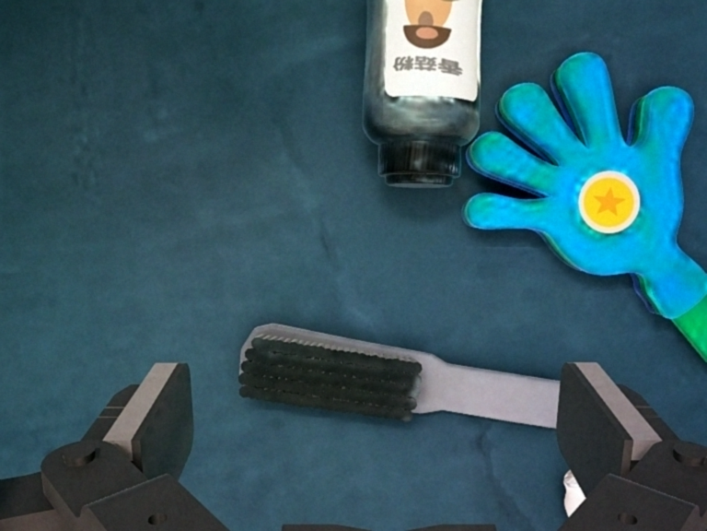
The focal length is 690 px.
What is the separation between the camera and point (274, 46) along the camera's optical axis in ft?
1.223

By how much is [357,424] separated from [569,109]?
0.207m

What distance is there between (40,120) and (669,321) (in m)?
0.365

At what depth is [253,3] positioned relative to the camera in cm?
37.1

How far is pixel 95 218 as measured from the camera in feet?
1.226

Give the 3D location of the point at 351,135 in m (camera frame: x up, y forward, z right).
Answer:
(0.071, 0.376, -0.001)

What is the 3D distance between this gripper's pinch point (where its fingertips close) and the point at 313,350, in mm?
190

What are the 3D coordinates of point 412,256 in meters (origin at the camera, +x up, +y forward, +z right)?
(0.005, 0.380, 0.033)

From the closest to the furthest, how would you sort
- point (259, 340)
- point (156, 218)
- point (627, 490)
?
point (627, 490), point (259, 340), point (156, 218)

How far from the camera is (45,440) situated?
378 millimetres

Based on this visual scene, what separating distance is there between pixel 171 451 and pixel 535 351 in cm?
28.0

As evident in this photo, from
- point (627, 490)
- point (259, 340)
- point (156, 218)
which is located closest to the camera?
point (627, 490)

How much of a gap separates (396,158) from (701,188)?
0.182 meters

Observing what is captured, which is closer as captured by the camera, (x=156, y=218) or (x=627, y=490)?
(x=627, y=490)

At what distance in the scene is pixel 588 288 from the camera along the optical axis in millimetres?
384

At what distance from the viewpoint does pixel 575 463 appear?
148mm

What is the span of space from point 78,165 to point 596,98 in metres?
0.277

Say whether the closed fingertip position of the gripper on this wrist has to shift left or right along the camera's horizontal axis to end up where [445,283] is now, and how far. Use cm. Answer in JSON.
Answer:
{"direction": "right", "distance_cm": 4.6}

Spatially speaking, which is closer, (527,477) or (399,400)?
(399,400)

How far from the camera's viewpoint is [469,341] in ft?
1.258

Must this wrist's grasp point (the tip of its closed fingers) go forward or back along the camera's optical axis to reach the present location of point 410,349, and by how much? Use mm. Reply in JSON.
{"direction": "forward", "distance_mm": 214}

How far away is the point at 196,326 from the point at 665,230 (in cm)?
25.6

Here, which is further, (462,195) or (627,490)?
(462,195)

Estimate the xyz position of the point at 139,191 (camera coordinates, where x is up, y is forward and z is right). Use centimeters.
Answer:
(4.0, 37.4, -11.7)

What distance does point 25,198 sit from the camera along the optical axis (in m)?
0.372

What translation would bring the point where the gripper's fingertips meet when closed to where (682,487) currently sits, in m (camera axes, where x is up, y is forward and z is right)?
(-0.004, -0.060, 0.046)

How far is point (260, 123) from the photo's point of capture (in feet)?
1.228
